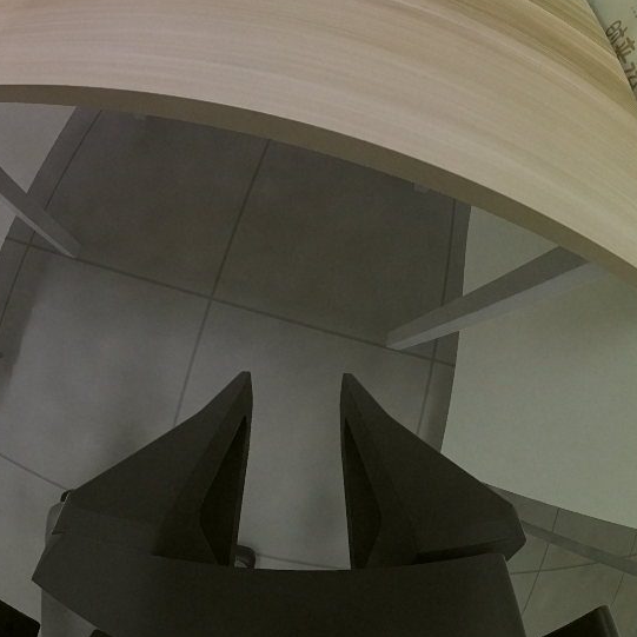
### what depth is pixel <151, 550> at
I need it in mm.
41

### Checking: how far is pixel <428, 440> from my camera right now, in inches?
36.3

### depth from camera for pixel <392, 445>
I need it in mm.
72

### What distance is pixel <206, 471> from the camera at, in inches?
2.7

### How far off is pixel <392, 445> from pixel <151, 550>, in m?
0.049

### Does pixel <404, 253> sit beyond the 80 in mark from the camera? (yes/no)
no

